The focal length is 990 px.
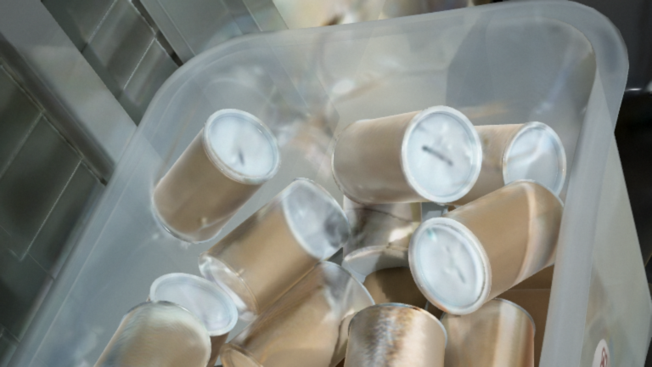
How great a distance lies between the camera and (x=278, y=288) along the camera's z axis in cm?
71.1

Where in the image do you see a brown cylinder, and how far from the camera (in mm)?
[229,178], 719 mm

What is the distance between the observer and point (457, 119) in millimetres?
671

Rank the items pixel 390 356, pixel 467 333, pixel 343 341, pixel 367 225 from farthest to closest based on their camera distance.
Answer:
pixel 367 225
pixel 343 341
pixel 467 333
pixel 390 356

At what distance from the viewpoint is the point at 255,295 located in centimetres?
69.7

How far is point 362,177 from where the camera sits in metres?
0.698

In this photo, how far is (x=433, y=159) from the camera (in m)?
0.662

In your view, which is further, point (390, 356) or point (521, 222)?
point (521, 222)

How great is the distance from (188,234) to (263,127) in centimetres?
10.5

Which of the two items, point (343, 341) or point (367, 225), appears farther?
point (367, 225)

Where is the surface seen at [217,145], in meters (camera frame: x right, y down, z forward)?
(-0.080, -0.028, 0.730)

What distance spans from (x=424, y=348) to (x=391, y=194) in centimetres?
12.2

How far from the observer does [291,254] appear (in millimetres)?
714

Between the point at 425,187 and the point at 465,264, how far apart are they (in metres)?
0.062

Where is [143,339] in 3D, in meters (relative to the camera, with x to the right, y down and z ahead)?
(-0.113, 0.096, 0.612)

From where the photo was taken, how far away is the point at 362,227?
75.4 cm

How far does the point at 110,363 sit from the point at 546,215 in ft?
0.971

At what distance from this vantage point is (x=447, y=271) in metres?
0.638
